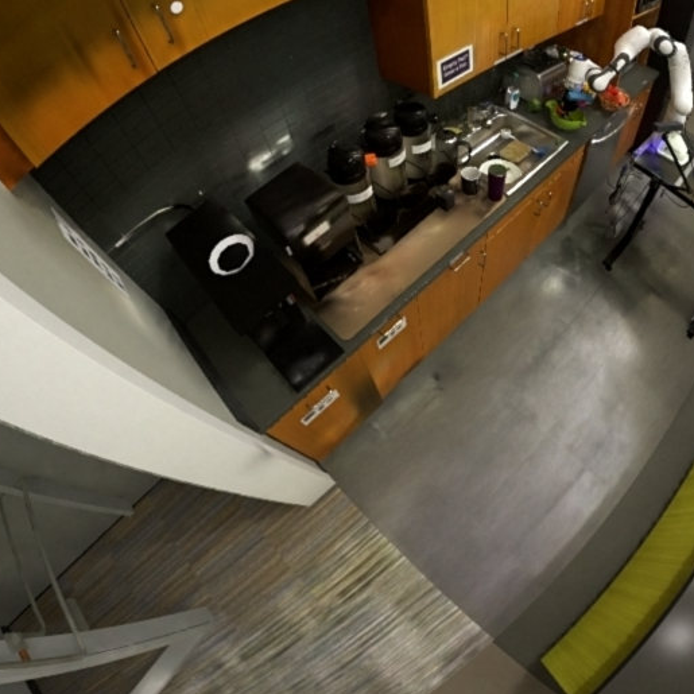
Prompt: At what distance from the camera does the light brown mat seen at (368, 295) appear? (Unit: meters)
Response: 1.54 metres.

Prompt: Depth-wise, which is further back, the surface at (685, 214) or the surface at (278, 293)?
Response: The surface at (685, 214).

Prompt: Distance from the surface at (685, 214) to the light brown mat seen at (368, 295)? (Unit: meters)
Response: 2.71 metres.

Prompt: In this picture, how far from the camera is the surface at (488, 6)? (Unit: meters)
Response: 1.07 metres.

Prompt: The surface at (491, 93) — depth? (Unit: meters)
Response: 1.92 metres.

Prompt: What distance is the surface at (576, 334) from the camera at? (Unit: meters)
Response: 2.15 metres.

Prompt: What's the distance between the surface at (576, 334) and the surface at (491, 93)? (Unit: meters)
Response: 1.48 metres.

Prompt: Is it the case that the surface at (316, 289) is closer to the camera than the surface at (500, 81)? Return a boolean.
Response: True

